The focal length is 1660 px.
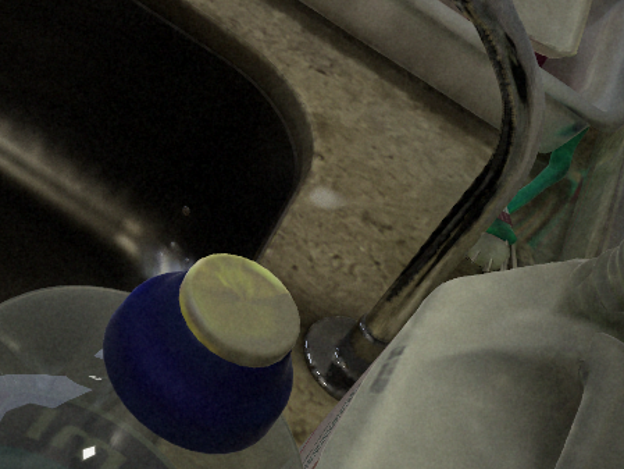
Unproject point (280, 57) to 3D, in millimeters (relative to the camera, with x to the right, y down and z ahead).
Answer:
(-20, -108, 1016)

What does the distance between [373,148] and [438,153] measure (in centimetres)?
5.0

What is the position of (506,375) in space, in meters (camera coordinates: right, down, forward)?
(0.065, 0.047, 0.559)

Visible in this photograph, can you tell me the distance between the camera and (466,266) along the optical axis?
3.203 feet

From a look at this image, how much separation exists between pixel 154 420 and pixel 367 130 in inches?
31.37

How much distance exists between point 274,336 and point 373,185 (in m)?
0.761

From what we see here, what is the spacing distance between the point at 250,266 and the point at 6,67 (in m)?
0.870

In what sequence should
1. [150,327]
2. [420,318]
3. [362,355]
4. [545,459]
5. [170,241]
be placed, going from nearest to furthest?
1. [150,327]
2. [545,459]
3. [420,318]
4. [362,355]
5. [170,241]

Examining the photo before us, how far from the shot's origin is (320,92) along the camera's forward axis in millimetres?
1014

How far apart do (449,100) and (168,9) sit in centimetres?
19.2

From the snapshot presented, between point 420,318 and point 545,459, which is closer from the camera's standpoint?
point 545,459

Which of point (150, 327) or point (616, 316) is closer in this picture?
point (150, 327)

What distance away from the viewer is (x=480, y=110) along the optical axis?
106.0cm

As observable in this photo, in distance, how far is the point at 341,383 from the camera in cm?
86.2

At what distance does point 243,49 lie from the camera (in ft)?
3.330

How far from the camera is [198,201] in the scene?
107.6 centimetres

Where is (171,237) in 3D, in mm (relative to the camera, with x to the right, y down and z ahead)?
(-91, 2, 1090)

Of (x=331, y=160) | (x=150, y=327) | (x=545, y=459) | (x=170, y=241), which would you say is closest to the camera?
(x=150, y=327)

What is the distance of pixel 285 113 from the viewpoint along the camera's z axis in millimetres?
1012

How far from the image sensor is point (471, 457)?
21.59 inches

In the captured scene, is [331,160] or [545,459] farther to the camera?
[331,160]

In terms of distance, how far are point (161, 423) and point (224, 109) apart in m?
0.827

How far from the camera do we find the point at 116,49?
1042 millimetres
